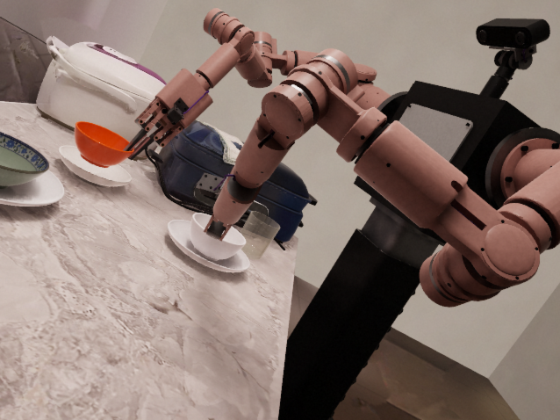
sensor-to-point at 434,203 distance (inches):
17.7
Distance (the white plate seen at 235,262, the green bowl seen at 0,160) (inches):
17.5
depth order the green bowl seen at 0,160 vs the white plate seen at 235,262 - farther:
white plate
